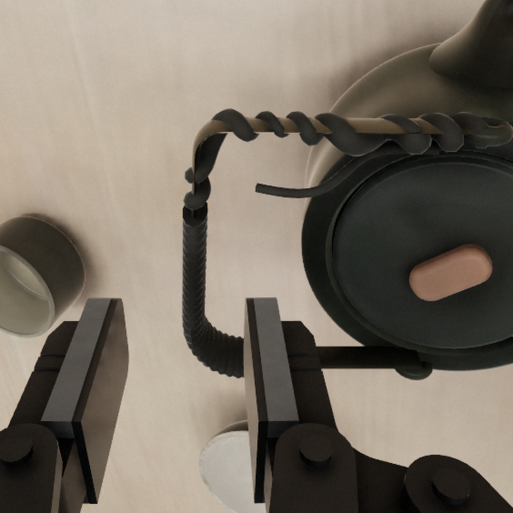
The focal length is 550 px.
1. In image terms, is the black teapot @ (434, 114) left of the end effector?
No
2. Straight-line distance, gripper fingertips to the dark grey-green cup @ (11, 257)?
212 millimeters
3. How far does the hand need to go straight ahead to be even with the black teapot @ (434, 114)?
37 millimeters
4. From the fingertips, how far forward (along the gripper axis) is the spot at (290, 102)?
118 millimeters
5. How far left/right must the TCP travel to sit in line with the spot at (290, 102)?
Right 35 millimeters
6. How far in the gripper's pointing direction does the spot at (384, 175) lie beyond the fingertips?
42 millimeters
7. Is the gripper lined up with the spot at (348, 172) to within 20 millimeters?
No
